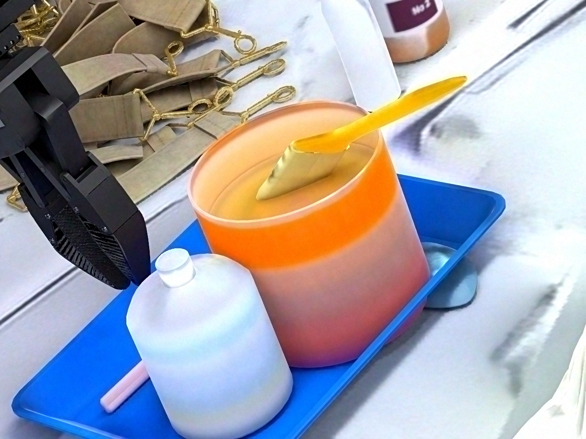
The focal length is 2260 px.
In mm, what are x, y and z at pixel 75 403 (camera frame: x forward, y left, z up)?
(1510, 145, -123)

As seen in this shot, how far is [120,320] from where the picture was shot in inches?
60.93

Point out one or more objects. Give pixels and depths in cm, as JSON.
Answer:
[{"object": "yellow brush", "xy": [321, 156], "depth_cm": 145.1}, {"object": "white bottle", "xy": [221, 393], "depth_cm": 140.7}, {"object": "tan strap", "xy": [106, 157], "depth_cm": 173.5}]

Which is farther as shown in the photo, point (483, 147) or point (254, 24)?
point (254, 24)

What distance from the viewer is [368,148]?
1.485m

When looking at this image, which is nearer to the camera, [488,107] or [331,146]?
[331,146]

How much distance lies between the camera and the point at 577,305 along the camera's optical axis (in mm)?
1434

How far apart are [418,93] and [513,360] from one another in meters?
0.183

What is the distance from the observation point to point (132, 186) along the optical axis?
1.712m

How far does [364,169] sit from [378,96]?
0.961 ft

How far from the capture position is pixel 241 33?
6.122 feet

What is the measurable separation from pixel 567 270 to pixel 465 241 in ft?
0.225

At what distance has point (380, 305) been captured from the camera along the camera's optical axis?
1.441m

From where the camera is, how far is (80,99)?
184.1 centimetres

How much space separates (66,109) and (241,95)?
35.3 centimetres

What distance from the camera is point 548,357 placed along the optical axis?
1401 mm

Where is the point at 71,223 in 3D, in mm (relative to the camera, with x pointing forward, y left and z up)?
(1510, 148, -3)

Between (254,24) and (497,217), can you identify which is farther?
(254,24)
